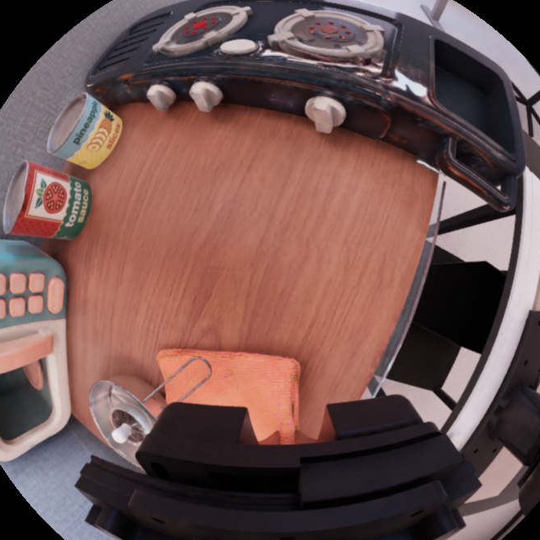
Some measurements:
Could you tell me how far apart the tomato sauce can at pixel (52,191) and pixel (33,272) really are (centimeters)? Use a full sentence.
A string stretched from the tomato sauce can at pixel (52,191) to pixel (33,272) would measure 7.5 centimeters.

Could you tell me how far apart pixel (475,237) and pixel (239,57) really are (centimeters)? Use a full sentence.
A string stretched from pixel (475,237) to pixel (239,57) would measure 113.4 centimeters.

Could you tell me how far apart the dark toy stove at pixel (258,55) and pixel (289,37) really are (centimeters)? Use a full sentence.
A string stretched from the dark toy stove at pixel (258,55) to pixel (289,37) would measure 2.6 centimeters.

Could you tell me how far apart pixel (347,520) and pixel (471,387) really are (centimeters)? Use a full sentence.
A string stretched from pixel (347,520) to pixel (471,387) would measure 21.5 centimeters.

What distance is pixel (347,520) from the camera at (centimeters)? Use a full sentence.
The distance from the camera to pixel (347,520) is 1.5 centimeters.

